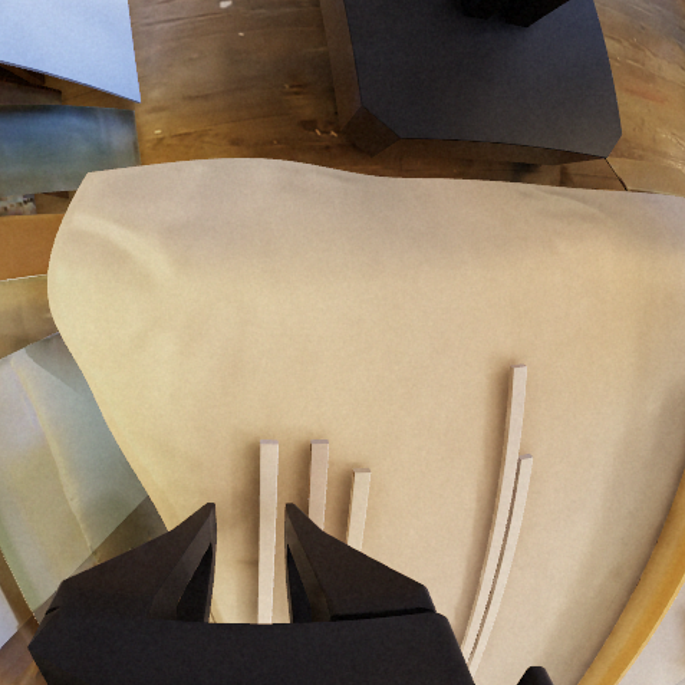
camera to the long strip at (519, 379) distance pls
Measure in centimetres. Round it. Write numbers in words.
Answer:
fifteen centimetres
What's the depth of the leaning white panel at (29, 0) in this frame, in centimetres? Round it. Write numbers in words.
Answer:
forty-three centimetres
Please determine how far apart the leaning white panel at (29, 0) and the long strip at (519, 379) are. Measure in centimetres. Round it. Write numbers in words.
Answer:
eighty-five centimetres
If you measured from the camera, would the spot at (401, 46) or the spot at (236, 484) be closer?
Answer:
the spot at (236, 484)
